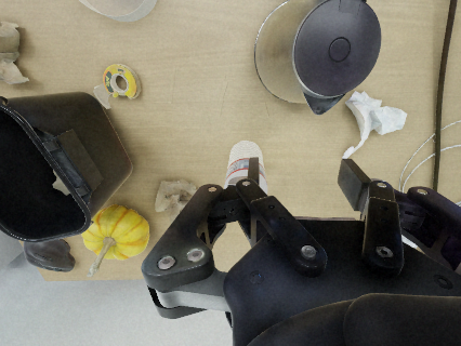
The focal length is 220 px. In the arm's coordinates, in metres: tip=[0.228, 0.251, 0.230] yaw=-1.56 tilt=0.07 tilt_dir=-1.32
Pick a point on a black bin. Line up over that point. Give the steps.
Black bin: at (20, 205)
Going straight down, the gripper lands at: (268, 106)
Error right in the picture ≈ -0.378 m
Error up in the picture ≈ -0.115 m
Picture right, in the arm's axes = (cos(yaw), sin(yaw)) = (cos(-1.56), sin(-1.56)) = (0.011, -1.000)
Picture up, in the arm's axes = (-sin(yaw), cos(yaw)) = (1.000, 0.011)
Move = error right × picture right + error up × picture up = -0.378 × (0.011, -1.000) + (-0.115) × (1.000, 0.011) = (-0.119, 0.377) m
New position = tip + move = (0.228, 0.251) + (-0.119, 0.377) = (0.109, 0.628) m
Distance to move = √((-0.119)² + 0.377²) = 0.395 m
Lined up before the move (within 0.02 m)? 0.395 ≥ 0.02, so no
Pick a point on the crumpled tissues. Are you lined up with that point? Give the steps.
Crumpled tissues: at (392, 117)
Going straight down, the gripper lands at: (268, 106)
Error right in the picture ≈ 0.210 m
Error up in the picture ≈ -0.013 m
Picture right, in the arm's axes = (cos(yaw), sin(yaw)) = (cos(-1.56), sin(-1.56)) = (0.011, -1.000)
Picture up, in the arm's axes = (-sin(yaw), cos(yaw)) = (1.000, 0.011)
Move = error right × picture right + error up × picture up = 0.210 × (0.011, -1.000) + (-0.013) × (1.000, 0.011) = (-0.011, -0.210) m
New position = tip + move = (0.228, 0.251) + (-0.011, -0.210) = (0.217, 0.041) m
Distance to move = √((-0.011)² + (-0.210)²) = 0.210 m
Lined up (within 0.02 m)? 0.210 ≥ 0.02, so no
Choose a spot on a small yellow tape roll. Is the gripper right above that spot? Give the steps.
Small yellow tape roll: at (127, 71)
Going straight down, the gripper lands at: (268, 106)
Error right in the picture ≈ -0.230 m
Error up in the picture ≈ 0.059 m
Picture right, in the arm's axes = (cos(yaw), sin(yaw)) = (cos(-1.56), sin(-1.56)) = (0.011, -1.000)
Picture up, in the arm's axes = (-sin(yaw), cos(yaw)) = (1.000, 0.011)
Move = error right × picture right + error up × picture up = -0.230 × (0.011, -1.000) + 0.059 × (1.000, 0.011) = (0.056, 0.231) m
New position = tip + move = (0.228, 0.251) + (0.056, 0.231) = (0.284, 0.482) m
Distance to move = √(0.056² + 0.231²) = 0.238 m
Lined up (within 0.02 m)? 0.238 ≥ 0.02, so no
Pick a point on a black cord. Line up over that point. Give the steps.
Black cord: at (444, 53)
Going straight down, the gripper lands at: (268, 106)
Error right in the picture ≈ 0.283 m
Error up in the picture ≈ 0.083 m
Picture right, in the arm's axes = (cos(yaw), sin(yaw)) = (cos(-1.56), sin(-1.56)) = (0.011, -1.000)
Picture up, in the arm's axes = (-sin(yaw), cos(yaw)) = (1.000, 0.011)
Move = error right × picture right + error up × picture up = 0.283 × (0.011, -1.000) + 0.083 × (1.000, 0.011) = (0.086, -0.282) m
New position = tip + move = (0.228, 0.251) + (0.086, -0.282) = (0.314, -0.031) m
Distance to move = √(0.086² + (-0.282)²) = 0.295 m
Lined up before the move (within 0.02 m)? 0.295 ≥ 0.02, so no
